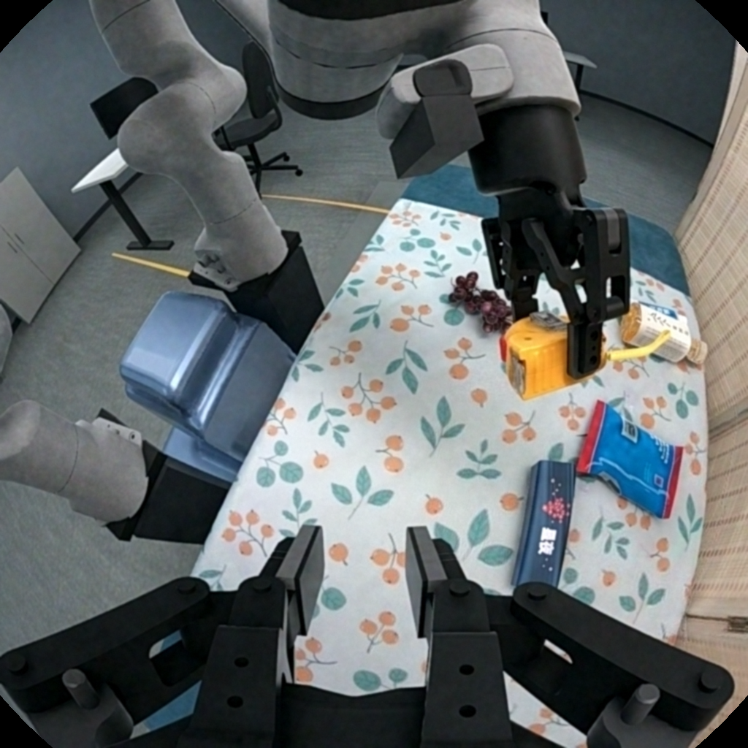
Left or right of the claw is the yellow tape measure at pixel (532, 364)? Right, that's it.
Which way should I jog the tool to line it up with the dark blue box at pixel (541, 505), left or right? Right, no doubt.
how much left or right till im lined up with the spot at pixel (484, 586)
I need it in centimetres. Estimate: 14.1 cm to the right.
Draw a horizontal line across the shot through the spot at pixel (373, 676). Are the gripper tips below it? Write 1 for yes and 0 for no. 0.
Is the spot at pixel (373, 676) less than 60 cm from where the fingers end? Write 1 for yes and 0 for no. 1
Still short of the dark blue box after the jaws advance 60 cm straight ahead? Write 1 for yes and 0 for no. 0
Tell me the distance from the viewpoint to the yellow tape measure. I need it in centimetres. The camera is 18.7 cm from the yellow tape measure.
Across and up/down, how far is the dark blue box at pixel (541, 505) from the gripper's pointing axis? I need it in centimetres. Aligning the claw with the dark blue box at pixel (541, 505) in the gripper frame takes 20.2 cm to the right and 9.4 cm down.
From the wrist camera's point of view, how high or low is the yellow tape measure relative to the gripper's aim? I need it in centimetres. Should be 6.9 cm up.
